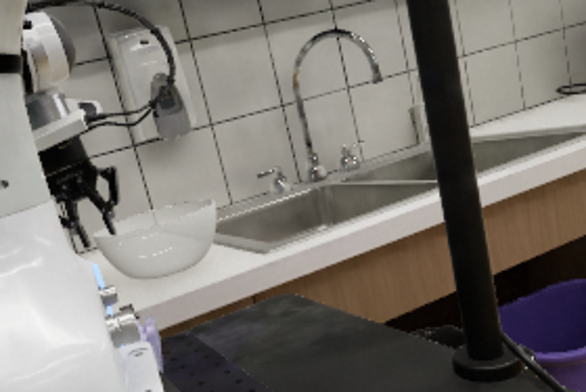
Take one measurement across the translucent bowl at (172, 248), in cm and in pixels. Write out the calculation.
Real size ≈ 17.3 cm
Opposite edges: (104, 257), (215, 229)
Apparent size = √((215 - 104)² + (257 - 229)²) = 114 px
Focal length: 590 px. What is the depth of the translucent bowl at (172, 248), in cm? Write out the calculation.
Depth = focal length × real size / apparent size = 590 × 17.3 / 114 = 89.5 cm
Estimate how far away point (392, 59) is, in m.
1.607
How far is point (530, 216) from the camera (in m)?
1.059
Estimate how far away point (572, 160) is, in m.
1.031
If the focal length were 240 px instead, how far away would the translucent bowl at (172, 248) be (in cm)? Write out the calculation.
Depth = focal length × real size / apparent size = 240 × 17.3 / 114 = 36.4 cm
